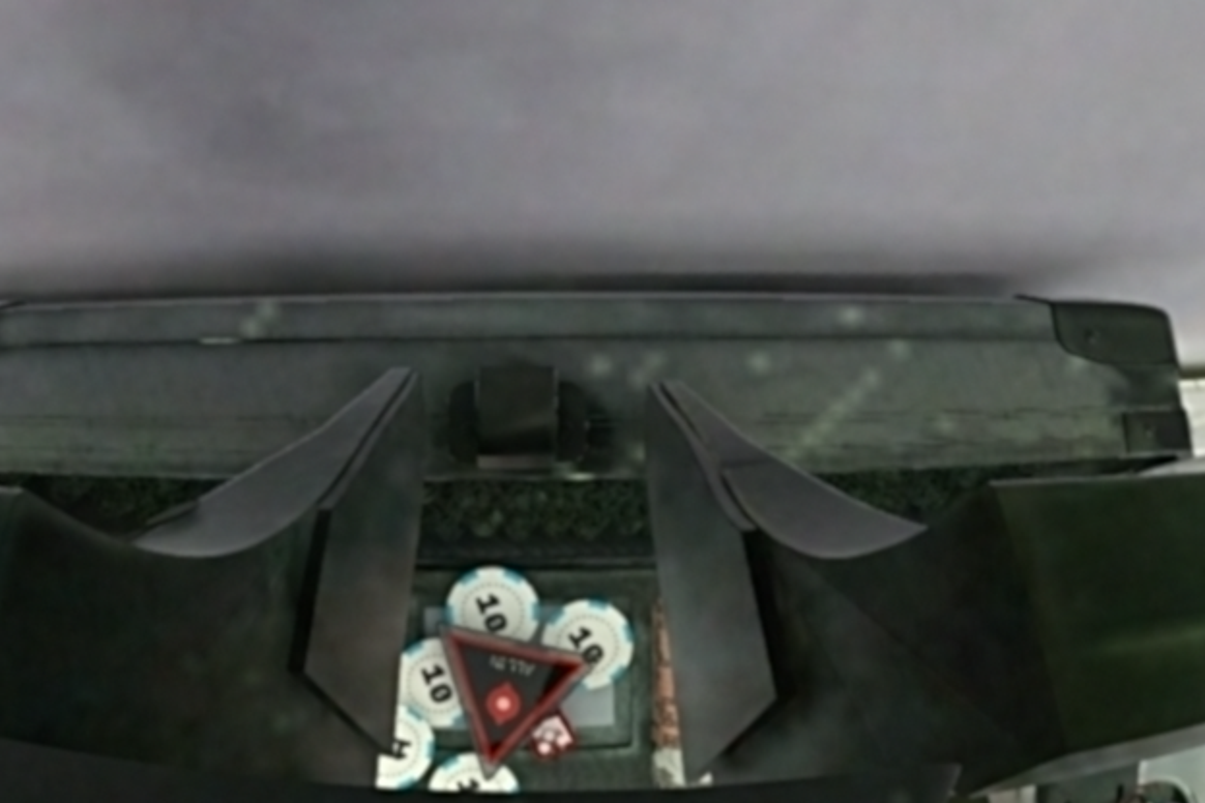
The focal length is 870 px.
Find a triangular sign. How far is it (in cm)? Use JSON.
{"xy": [507, 668], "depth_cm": 34.2}
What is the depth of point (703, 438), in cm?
11.1
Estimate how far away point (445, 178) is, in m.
0.14
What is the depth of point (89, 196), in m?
0.13
